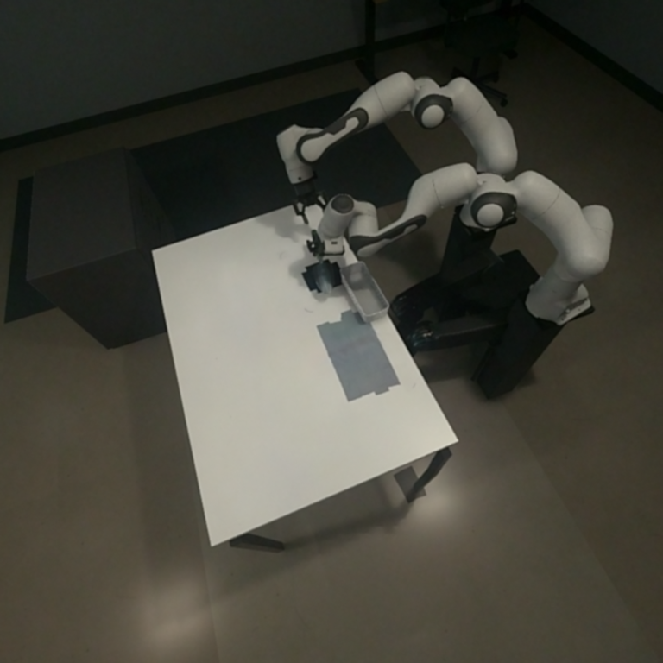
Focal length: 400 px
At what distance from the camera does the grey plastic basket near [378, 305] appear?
about 1.52 metres
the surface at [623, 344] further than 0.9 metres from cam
yes
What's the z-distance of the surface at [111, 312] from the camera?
about 2.14 metres
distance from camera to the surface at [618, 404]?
about 2.02 metres
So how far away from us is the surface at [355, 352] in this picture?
about 1.43 metres
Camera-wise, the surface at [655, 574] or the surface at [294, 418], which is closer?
the surface at [294, 418]
